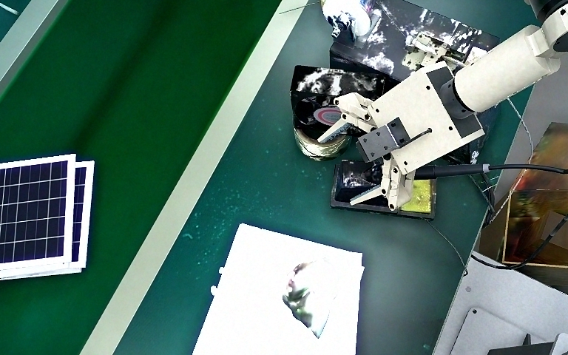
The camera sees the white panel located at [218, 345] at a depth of 736 millimeters.
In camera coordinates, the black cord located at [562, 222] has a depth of 716 millimeters.
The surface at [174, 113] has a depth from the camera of 918 millimeters.
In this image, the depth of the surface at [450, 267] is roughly 767 millimeters.
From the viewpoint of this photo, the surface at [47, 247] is 808 millimeters away.
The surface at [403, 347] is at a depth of 736 millimeters.
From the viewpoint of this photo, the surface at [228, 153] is 861 millimeters away.
